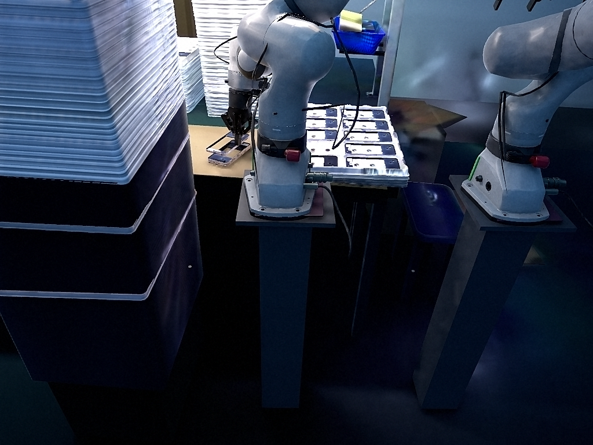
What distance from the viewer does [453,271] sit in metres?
1.27

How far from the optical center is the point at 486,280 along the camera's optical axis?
116.5cm

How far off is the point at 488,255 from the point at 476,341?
0.35 metres

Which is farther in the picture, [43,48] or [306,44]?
[306,44]

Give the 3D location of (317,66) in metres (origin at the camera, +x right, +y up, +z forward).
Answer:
(0.039, 0.298, 0.821)

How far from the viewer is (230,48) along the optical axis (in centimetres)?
126.2

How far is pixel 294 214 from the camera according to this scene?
3.196 ft

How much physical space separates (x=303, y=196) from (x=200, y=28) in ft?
2.98

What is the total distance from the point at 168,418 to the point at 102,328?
18.82 inches

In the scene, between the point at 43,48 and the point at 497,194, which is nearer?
the point at 43,48

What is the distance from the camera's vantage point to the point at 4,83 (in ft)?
2.38

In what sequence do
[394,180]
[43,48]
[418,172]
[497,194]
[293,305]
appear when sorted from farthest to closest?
[418,172]
[394,180]
[293,305]
[497,194]
[43,48]

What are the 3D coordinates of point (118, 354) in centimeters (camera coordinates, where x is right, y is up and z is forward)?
(-45.7, -34.0, 110.5)

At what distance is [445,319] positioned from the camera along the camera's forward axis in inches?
52.05

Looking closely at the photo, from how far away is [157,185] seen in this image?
1027 mm

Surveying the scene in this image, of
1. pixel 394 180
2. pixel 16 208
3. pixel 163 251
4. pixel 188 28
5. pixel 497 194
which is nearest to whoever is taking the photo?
pixel 16 208

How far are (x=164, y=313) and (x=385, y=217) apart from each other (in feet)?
4.81

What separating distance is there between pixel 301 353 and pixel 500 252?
0.65m

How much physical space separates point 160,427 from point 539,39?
4.752ft

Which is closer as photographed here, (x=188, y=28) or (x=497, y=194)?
(x=497, y=194)

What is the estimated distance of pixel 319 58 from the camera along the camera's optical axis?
0.81m

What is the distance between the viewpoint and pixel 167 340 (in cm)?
118.1

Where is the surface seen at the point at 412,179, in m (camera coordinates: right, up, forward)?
(0.586, 0.218, 2.172)
